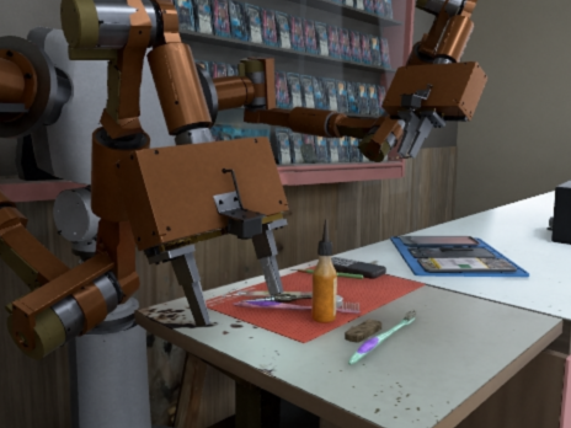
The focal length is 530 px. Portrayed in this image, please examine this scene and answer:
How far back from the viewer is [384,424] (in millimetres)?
466

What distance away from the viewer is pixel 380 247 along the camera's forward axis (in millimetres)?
1094

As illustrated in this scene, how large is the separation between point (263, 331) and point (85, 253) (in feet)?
1.946

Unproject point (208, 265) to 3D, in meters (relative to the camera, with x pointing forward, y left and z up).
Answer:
(1.990, 0.282, -0.188)

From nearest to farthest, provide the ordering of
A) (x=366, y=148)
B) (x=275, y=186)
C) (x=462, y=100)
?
(x=275, y=186), (x=462, y=100), (x=366, y=148)

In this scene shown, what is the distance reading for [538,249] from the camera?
1.086 meters

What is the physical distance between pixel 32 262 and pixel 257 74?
85.3 cm

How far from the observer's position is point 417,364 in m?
0.577

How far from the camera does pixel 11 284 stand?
59.05 inches

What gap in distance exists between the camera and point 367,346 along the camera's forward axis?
1.971 ft

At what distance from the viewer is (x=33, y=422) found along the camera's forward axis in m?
1.599

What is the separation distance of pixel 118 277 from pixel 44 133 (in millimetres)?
466

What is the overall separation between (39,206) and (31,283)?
95.3cm

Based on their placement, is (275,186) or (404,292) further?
(404,292)

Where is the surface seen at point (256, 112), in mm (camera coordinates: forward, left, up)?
(1396, 75, 267)

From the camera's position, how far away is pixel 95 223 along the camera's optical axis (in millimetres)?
1087

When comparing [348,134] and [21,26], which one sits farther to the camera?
[21,26]
